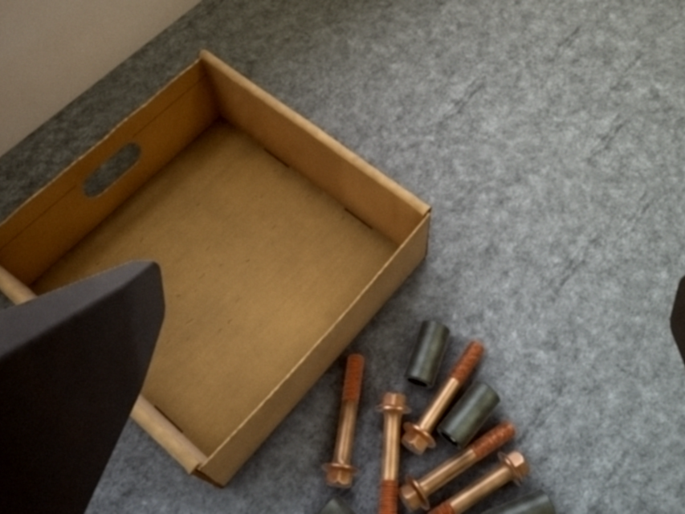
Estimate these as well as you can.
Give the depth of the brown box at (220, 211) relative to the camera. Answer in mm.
About 433 mm.
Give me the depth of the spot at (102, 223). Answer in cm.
About 43.3 cm.
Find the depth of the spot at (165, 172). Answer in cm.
About 44.8 cm.
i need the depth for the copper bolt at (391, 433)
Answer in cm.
About 35.8 cm.
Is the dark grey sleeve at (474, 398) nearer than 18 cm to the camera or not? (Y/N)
N.
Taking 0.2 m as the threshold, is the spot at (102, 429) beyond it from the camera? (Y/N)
N.
